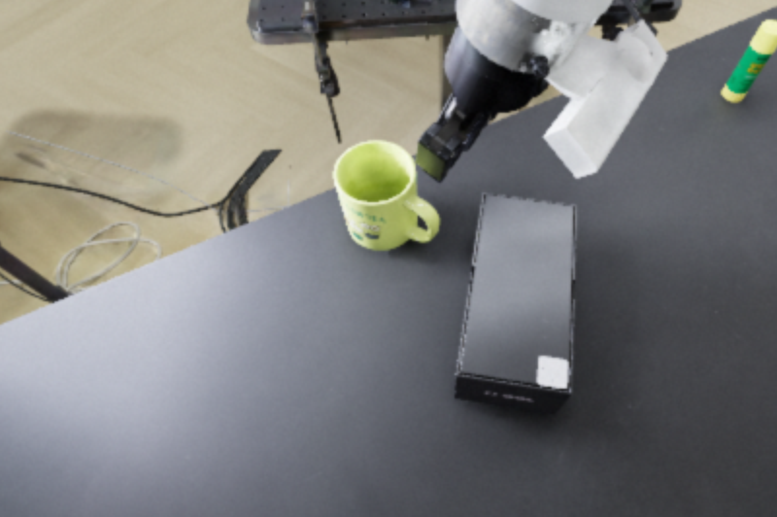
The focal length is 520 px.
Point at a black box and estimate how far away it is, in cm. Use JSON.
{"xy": [517, 278], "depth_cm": 50.6}
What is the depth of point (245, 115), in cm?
172.2
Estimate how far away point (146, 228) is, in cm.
148.2
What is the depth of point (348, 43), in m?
1.924
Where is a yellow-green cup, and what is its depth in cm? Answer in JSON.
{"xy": [379, 226], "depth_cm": 56.1}
